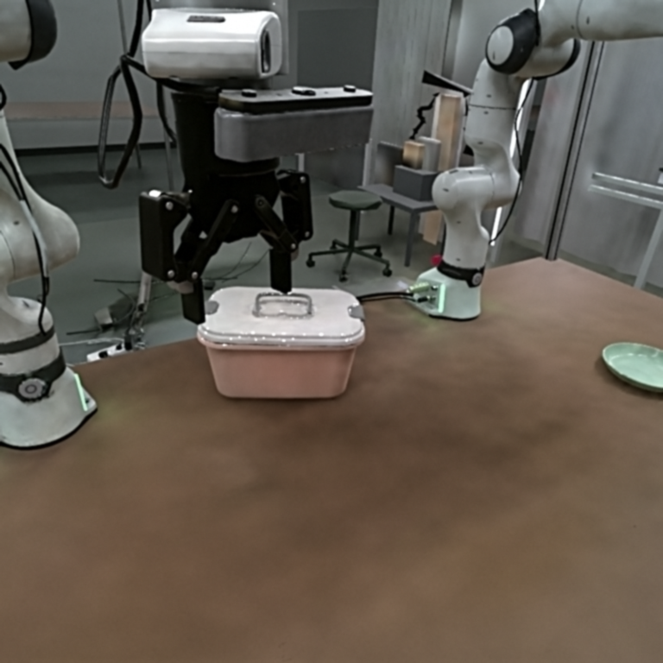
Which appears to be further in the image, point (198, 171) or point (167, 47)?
point (198, 171)

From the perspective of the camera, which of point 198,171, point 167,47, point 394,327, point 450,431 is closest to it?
point 167,47

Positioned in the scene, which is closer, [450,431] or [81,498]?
[81,498]

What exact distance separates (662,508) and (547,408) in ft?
0.916

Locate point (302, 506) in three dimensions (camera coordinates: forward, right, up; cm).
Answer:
(82.2, -4.6, -27.9)

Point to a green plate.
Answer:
(621,358)

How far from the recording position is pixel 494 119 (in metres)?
1.180

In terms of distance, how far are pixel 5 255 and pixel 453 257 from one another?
100.2 centimetres

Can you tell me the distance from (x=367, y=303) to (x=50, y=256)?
2.830 feet

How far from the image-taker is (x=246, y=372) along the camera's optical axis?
3.334 feet

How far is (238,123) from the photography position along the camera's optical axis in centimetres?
27.6

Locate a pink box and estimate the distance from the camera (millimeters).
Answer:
(236, 380), 1027 millimeters

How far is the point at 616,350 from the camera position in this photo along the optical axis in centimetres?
127.9

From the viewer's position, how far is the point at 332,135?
0.327m

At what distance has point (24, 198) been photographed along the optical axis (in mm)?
743

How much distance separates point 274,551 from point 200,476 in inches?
7.78

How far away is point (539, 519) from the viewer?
2.696ft

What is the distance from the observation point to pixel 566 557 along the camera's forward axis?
29.98 inches

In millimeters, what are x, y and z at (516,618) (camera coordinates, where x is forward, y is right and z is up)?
(675, 243, -376)
